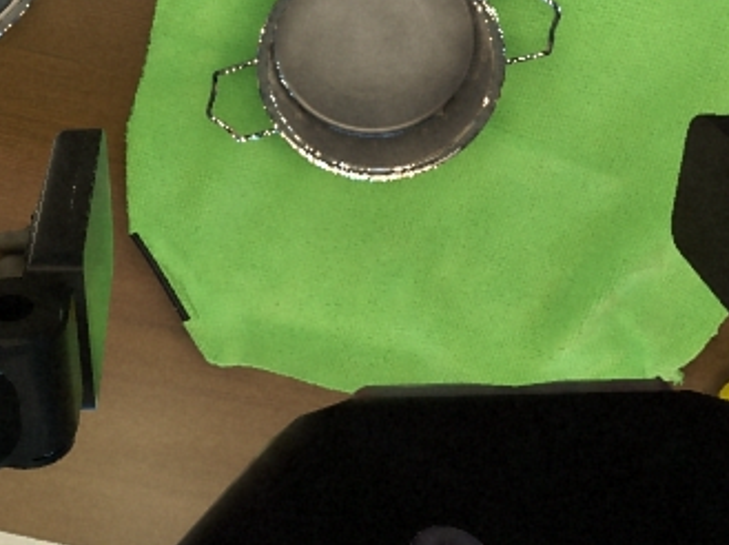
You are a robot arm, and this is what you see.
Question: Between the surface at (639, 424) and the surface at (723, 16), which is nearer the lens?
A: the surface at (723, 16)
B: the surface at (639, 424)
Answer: B

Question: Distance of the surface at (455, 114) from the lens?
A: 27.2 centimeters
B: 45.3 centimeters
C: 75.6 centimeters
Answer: B

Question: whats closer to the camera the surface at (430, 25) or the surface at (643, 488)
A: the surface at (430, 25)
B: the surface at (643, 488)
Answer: B

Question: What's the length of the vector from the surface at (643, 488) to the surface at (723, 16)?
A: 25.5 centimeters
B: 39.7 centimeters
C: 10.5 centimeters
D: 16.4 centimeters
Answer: B

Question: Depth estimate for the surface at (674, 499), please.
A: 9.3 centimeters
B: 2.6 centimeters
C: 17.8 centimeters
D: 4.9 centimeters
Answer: A

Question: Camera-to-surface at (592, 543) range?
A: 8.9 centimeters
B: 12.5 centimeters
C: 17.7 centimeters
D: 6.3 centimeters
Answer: A

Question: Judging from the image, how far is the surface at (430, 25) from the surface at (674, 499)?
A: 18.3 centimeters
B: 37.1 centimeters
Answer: B

